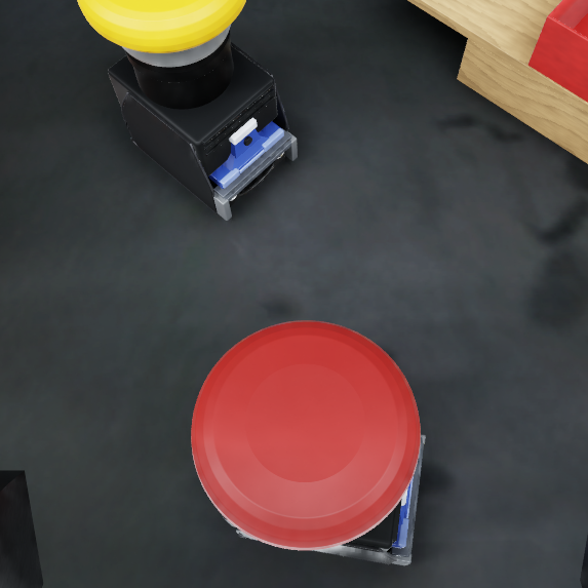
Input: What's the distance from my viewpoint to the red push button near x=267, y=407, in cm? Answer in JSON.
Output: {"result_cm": 12.4}
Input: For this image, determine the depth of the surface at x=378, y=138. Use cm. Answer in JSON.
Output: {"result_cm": 22.8}
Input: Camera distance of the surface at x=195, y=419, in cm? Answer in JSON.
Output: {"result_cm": 12.7}
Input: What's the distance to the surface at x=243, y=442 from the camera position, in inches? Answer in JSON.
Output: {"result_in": 4.8}
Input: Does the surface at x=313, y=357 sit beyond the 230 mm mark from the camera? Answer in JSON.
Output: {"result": false}
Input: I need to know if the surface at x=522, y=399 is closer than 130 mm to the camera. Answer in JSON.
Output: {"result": false}
